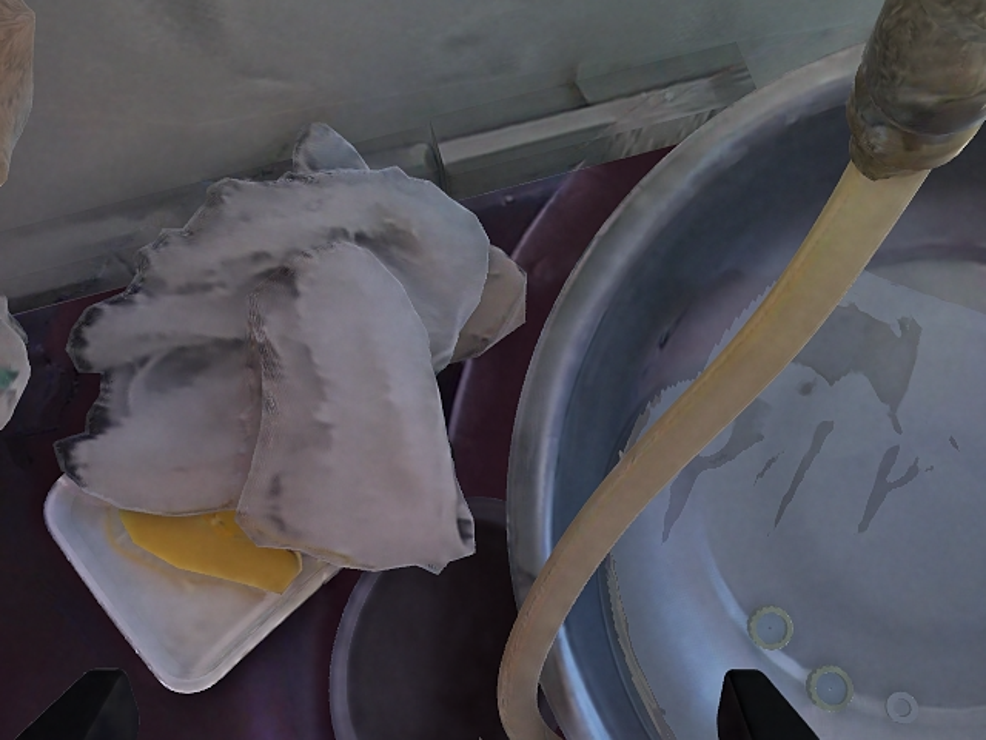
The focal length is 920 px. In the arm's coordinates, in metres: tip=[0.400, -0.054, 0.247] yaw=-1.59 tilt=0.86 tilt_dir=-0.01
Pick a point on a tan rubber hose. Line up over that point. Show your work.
Tan rubber hose: at (556, 591)
Where the gripper would land: (479, 676)
Offset right in the picture ≈ 0.028 m
Offset up in the picture ≈ 0.029 m
Picture right, in the arm's axes = (cos(yaw), sin(yaw)) = (cos(-1.59), sin(-1.59)) = (-0.019, -1.000)
Picture up, in the arm's axes = (-sin(yaw), cos(yaw)) = (1.000, -0.019)
Move = offset right · picture right + offset up · picture up = 0.028 · (-0.019, -1.000) + 0.029 · (1.000, -0.019) = (0.028, -0.029) m
Goal = tip + move = (0.400, -0.054) + (0.028, -0.029) = (0.428, -0.083) m
Distance to move = √(0.028² + (-0.029)²) = 0.040 m
Lined up to begin with (within 0.02 m)? 0.040 ≥ 0.02, so no
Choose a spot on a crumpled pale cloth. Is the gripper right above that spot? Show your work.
Crumpled pale cloth: at (325, 313)
Where the gripper would land: (479, 676)
Offset right in the picture ≈ -0.060 m
Offset up in the picture ≈ 0.136 m
Picture right, in the arm's axes = (cos(yaw), sin(yaw)) = (cos(-1.59), sin(-1.59)) = (-0.019, -1.000)
Picture up, in the arm's axes = (-sin(yaw), cos(yaw)) = (1.000, -0.019)
Move = offset right · picture right + offset up · picture up = -0.060 · (-0.019, -1.000) + 0.136 · (1.000, -0.019) = (0.137, 0.057) m
Goal = tip + move = (0.400, -0.054) + (0.137, 0.057) = (0.537, 0.003) m
Distance to move = √(0.137² + 0.057²) = 0.148 m
Lined up (within 0.02 m)? 0.148 ≥ 0.02, so no
